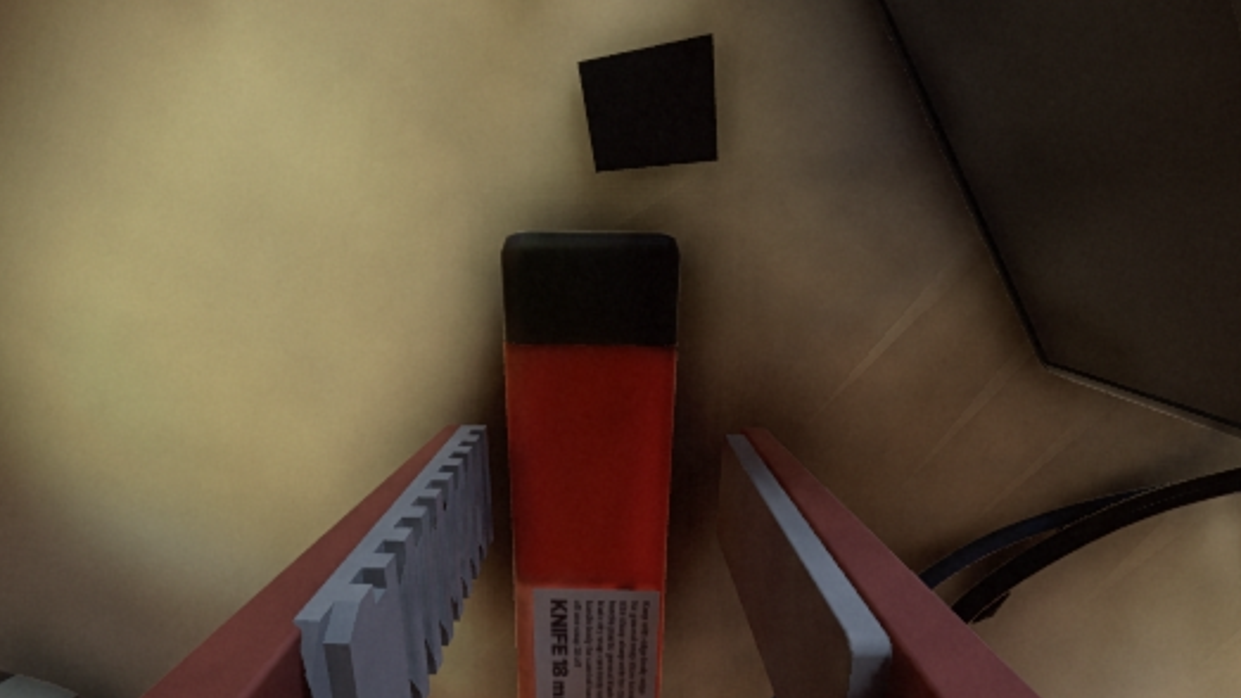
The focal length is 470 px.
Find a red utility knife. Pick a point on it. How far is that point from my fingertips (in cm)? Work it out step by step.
Where the fingertips would meet: pixel (604, 488), depth ≈ 7.6 cm
Red utility knife: pixel (603, 328), depth ≈ 6.5 cm
Forward = object depth − fingertip depth = 6.5 − 7.6 = -1.1 cm
Right of the fingertips ≈ 0.0 cm
Down from the fingertips ≈ -2.4 cm
Total distance = √(forward² + right² + down²) = √((-1.1)² + 0.0² + (-2.4)²) = 2.6 cm
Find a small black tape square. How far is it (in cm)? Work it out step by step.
Pixel: (665, 129)
Edge pixels: (586, 118), (713, 97)
Apparent size = √((713 − 586)² + (118 − 97)²) = 129 px
Real size ≈ 1.9 cm
Distance = focal length × real size ÷ apparent size = 470 × 1.9 ÷ 129 = 6.9 cm
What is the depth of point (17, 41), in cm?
7.3
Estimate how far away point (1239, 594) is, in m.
0.090
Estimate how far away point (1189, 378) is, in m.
0.057
